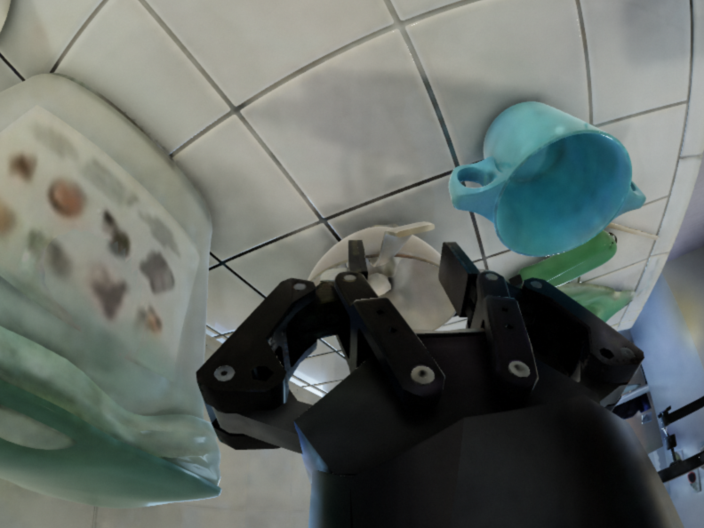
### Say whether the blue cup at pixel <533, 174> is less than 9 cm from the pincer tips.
No.

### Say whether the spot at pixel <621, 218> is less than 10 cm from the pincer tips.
No.

